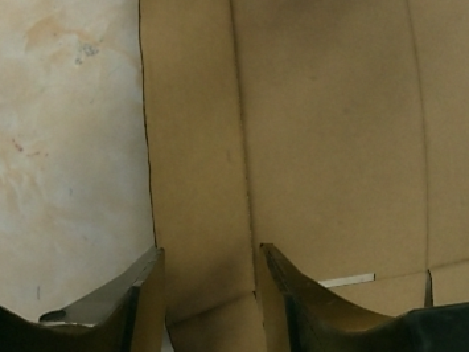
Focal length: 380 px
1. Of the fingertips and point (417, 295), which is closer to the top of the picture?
the fingertips
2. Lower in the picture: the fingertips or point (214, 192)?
the fingertips
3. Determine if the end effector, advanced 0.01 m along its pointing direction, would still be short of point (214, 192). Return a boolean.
true
